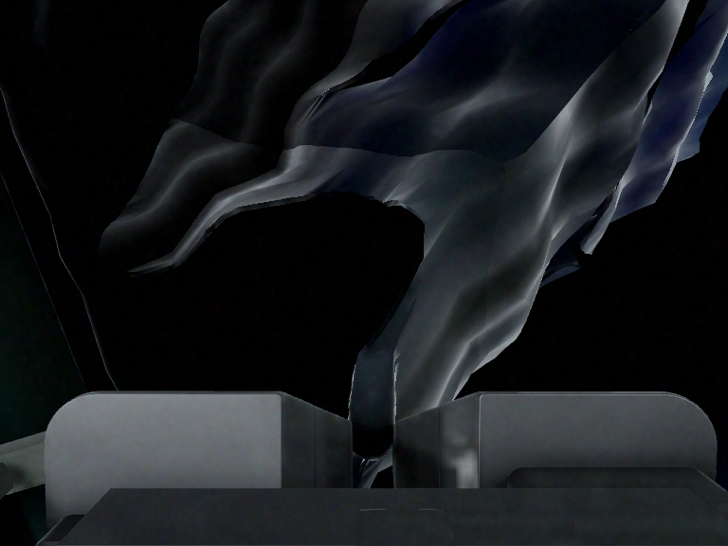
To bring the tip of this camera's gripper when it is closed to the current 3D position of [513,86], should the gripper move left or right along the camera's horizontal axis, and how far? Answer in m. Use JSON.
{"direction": "right", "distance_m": 0.032}

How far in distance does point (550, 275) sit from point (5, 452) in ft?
2.375

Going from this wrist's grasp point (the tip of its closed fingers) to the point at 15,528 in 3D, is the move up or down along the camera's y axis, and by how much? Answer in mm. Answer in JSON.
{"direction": "down", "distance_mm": 272}

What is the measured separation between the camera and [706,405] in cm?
37.1

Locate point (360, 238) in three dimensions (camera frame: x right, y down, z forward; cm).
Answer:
(-0.2, -1.8, 35.1)

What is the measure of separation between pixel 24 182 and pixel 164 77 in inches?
4.62

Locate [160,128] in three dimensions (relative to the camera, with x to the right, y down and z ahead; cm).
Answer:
(-10.6, -7.5, 35.3)

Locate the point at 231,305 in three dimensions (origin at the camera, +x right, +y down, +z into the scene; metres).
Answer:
(-0.071, 0.018, 0.365)

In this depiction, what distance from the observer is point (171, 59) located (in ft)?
1.162

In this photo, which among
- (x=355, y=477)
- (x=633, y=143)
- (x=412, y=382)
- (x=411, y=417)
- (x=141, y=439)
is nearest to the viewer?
(x=141, y=439)

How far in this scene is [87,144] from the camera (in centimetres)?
36.5

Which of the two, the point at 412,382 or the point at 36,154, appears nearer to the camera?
the point at 412,382

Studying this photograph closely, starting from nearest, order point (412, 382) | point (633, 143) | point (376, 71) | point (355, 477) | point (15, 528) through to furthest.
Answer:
point (412, 382) → point (633, 143) → point (355, 477) → point (376, 71) → point (15, 528)

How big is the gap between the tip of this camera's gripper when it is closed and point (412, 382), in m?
0.019

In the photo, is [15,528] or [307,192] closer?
[307,192]

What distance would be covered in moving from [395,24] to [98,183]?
22.0 centimetres

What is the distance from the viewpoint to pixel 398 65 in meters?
0.337

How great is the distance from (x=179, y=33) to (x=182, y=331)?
159 mm

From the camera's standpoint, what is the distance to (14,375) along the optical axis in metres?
0.794

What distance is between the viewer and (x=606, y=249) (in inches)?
13.91

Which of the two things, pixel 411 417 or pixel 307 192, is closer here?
pixel 411 417

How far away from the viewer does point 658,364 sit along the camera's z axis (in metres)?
0.368

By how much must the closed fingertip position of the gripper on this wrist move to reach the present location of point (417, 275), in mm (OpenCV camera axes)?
(8, -38, -17)

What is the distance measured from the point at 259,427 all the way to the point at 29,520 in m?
0.884

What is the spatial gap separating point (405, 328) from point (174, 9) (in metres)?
0.283

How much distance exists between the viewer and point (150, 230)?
23.1 centimetres

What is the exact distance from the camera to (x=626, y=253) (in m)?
0.355
